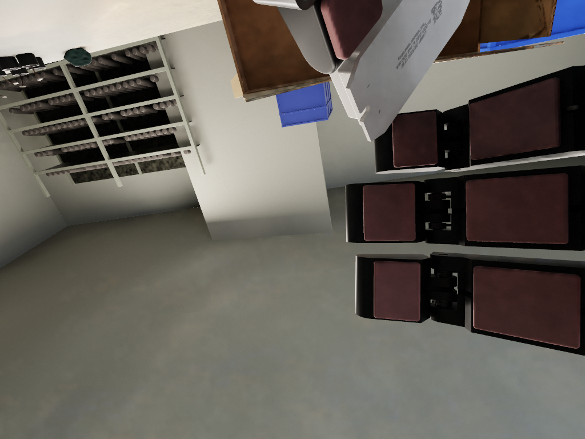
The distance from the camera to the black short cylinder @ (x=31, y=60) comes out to 112.7 centimetres.
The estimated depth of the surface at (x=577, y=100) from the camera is 9.8 centimetres.
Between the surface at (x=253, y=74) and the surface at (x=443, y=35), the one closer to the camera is the surface at (x=443, y=35).
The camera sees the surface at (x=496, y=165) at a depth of 13.1 centimetres.
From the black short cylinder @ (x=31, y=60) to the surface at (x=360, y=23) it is 155.6 centimetres.
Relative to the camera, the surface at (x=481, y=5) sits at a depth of 37.0 centimetres.
